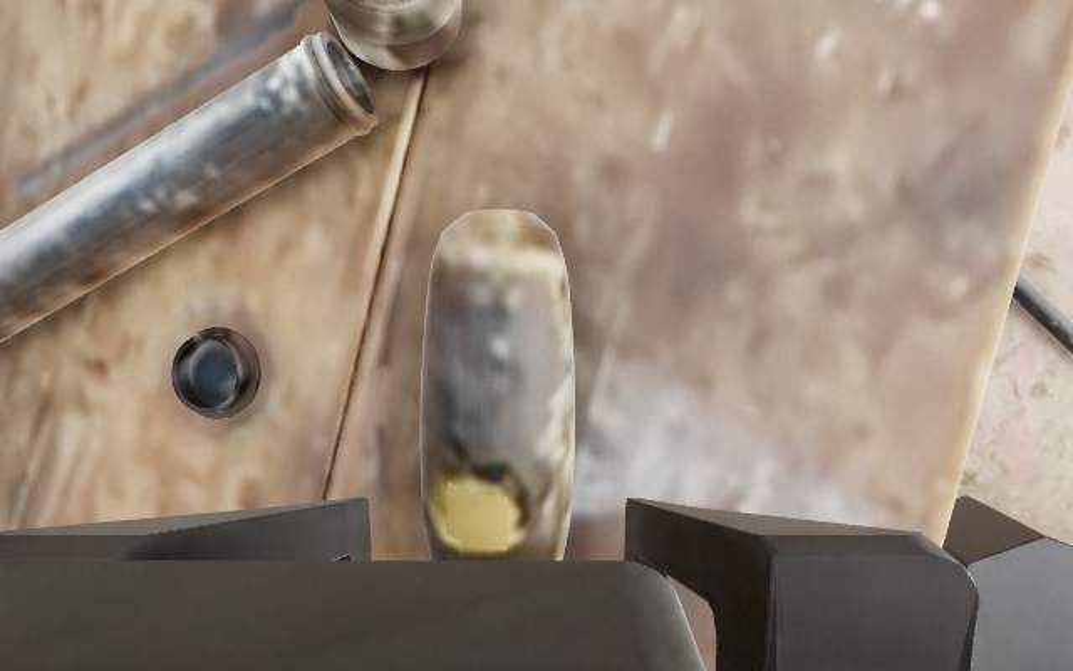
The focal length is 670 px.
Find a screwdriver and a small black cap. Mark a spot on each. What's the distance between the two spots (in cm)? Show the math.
Screwdriver: at (475, 327), depth ~ 13.2 cm
Small black cap: at (210, 386), depth ~ 17.9 cm
Difference across the image ~ 7.7 cm
Depth difference = 17.9 - 13.2 = 4.7 cm
Distance = sqrt(difference across the image**2 + depth difference**2) = sqrt(7.7**2 + 4.7**2) = 9.0 cm
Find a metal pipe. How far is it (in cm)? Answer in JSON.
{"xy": [84, 249], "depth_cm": 16.6}
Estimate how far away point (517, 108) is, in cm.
16.6
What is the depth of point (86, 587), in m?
0.058
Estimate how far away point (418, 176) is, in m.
0.171
